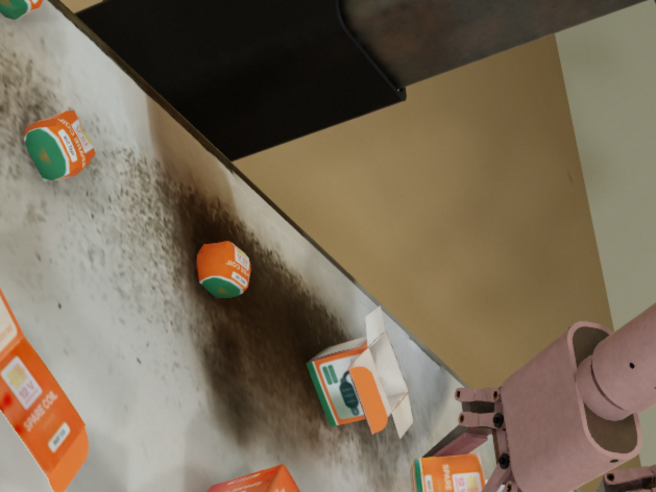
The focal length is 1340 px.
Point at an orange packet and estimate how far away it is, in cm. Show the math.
Position in the image: (67, 138)
Edges: (45, 118), (74, 176)
Size in the image = sqrt((74 - 45)^2 + (176 - 118)^2) = 65 px
Real size ≈ 3.4 cm
Depth = focal length * real size / size in the image = 1340 * 3.4 / 65 = 70.1 cm
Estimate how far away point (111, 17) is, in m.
1.236
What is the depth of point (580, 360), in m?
0.814
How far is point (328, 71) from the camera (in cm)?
115.0
